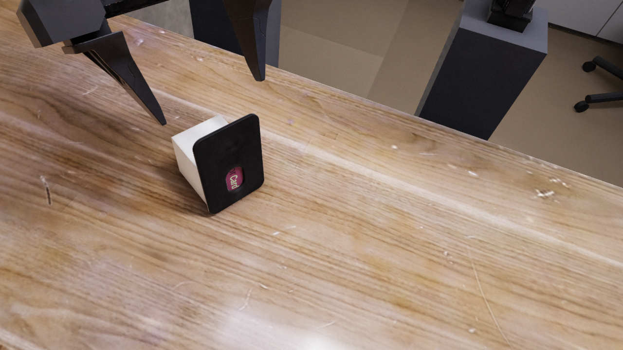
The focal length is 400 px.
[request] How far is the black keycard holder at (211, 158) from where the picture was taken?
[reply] Approx. 341 millimeters.
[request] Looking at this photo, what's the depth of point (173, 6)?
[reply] Approx. 1459 millimeters.
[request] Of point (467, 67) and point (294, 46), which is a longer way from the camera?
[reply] Point (294, 46).
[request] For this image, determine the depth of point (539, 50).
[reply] Approx. 628 millimeters.
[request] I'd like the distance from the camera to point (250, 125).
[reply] Approx. 349 millimeters.
